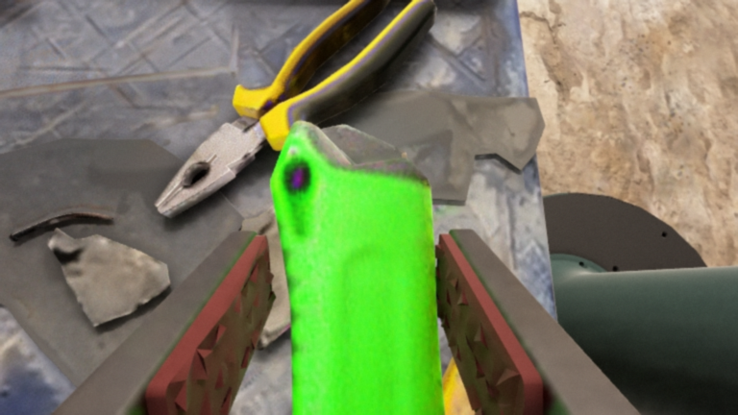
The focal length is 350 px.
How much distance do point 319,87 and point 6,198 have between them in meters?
0.173

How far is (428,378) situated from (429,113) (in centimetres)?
16.8

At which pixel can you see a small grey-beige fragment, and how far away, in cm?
(95,266), 17.2 cm

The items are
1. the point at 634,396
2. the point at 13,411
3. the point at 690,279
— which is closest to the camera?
the point at 13,411

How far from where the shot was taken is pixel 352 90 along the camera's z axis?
0.189 metres

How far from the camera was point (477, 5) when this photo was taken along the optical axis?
230mm

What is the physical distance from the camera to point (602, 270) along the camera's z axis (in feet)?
1.964

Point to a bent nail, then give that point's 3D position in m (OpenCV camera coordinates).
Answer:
(62, 217), at (-0.155, 0.005, 0.177)

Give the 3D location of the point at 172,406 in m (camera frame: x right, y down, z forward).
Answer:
(-0.020, 0.020, 0.035)

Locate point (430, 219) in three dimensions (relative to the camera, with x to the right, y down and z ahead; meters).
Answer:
(0.013, 0.003, 0.073)

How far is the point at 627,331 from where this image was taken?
349 millimetres

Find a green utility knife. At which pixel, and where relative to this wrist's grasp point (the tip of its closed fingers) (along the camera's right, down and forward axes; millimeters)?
(356,246), offset (1, -5, -4)

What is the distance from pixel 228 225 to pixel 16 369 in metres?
0.115

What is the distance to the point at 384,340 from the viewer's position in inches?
2.56

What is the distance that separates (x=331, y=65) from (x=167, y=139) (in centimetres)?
10.4

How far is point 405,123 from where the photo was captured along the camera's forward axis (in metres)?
0.203

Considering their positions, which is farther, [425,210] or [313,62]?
[313,62]

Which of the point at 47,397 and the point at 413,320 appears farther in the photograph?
the point at 47,397

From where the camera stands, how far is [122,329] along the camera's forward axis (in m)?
0.168

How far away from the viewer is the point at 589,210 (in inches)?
25.04
